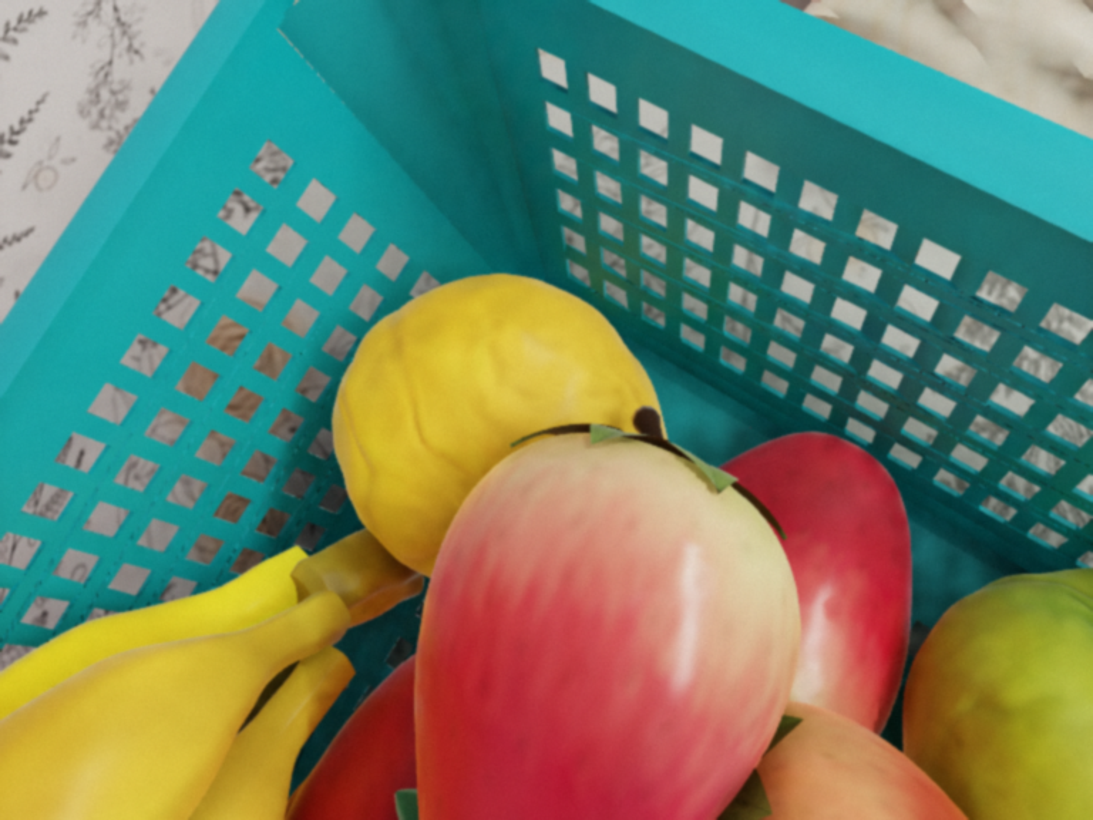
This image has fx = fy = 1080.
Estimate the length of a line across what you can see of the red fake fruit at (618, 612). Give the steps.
True span ≈ 5.5 cm
Endpoints: (423, 612), (799, 612)
Span in the image = 799 - 423 = 376 px
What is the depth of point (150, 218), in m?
0.186
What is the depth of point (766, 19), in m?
0.163
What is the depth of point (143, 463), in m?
0.293
